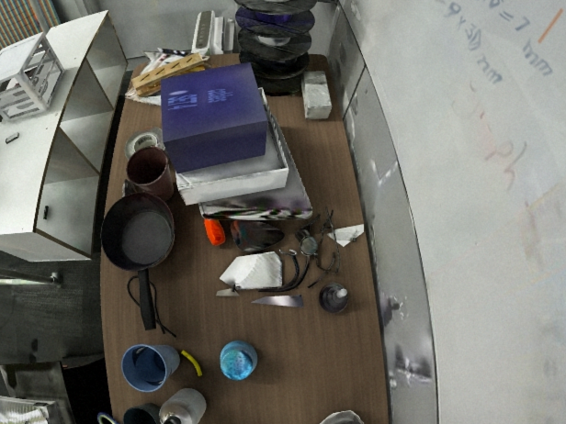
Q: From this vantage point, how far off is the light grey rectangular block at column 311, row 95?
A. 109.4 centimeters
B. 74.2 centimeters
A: B.
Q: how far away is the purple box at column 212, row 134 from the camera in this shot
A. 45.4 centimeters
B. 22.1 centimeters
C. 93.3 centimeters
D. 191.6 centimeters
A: A.
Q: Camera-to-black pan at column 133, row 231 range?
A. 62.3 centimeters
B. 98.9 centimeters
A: A.
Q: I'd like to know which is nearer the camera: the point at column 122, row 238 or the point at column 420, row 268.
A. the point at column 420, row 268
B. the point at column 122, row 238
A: A.
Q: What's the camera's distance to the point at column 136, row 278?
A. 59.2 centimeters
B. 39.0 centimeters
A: A.
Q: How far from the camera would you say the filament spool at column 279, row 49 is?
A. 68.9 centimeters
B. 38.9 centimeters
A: A.
